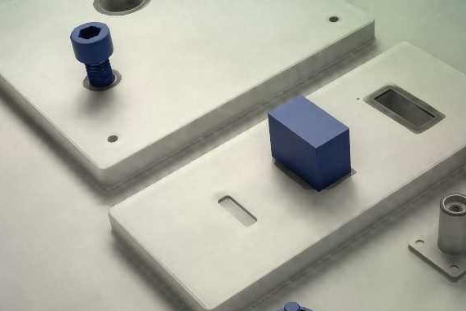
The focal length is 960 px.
**Which has the larger depth value, the blue bolt near 86,38 or the blue rectangular block near 324,153?
[1] the blue rectangular block [2] the blue bolt**
2

**I'd like to know the width of the blue rectangular block near 324,153.
[1] 0.029 metres [2] 0.060 metres**
1

**Ignore everything else; how wide is the blue bolt near 86,38?
[1] 0.026 metres [2] 0.012 metres**
2

**Actual length of the blue bolt near 86,38, please.
[1] 0.104 metres [2] 0.010 metres [3] 0.047 metres [4] 0.022 metres**
4

